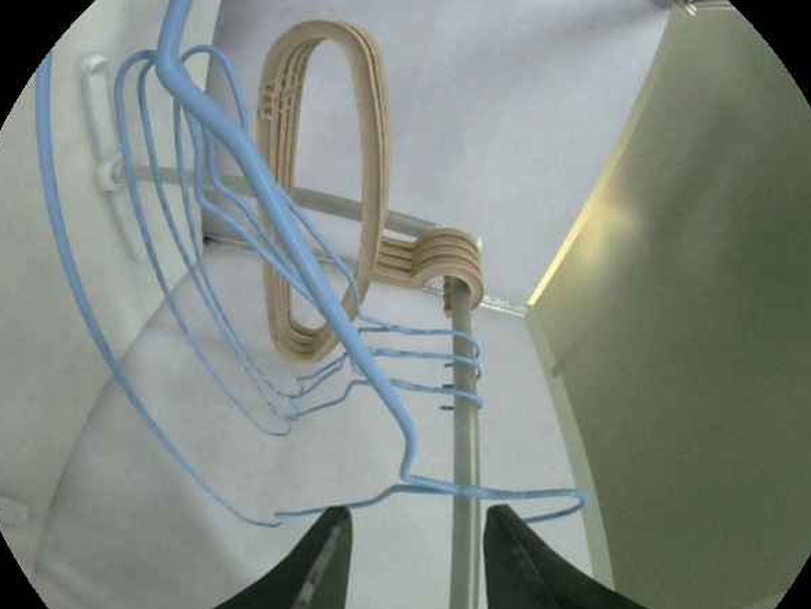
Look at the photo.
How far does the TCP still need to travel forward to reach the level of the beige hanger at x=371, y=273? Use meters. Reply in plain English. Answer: Roughly 0.217m ahead of the tips.
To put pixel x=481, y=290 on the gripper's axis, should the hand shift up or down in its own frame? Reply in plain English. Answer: It's up.
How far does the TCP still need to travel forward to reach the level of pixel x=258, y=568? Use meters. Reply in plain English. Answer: Roughly 0.244m ahead of the tips.
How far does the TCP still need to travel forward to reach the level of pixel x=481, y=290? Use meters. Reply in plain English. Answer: Roughly 0.224m ahead of the tips.
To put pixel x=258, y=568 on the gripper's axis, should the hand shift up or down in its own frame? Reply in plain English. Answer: It's down in the gripper's frame.
